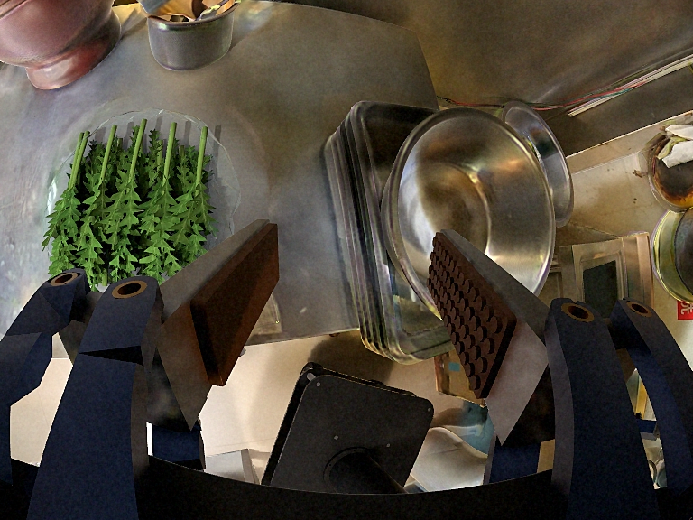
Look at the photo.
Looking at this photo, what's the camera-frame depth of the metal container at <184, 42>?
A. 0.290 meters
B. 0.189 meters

A

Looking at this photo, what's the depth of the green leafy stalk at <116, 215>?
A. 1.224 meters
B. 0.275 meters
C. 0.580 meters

B

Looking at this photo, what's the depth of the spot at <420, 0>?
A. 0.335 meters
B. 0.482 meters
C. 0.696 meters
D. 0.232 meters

B

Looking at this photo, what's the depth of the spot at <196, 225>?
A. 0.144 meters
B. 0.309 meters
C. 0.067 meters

B

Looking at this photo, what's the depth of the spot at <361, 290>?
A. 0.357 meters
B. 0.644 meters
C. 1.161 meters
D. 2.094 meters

A

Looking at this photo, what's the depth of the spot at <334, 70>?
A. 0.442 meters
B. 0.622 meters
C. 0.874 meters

A

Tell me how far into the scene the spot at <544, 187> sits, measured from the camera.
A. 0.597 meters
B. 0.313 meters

B

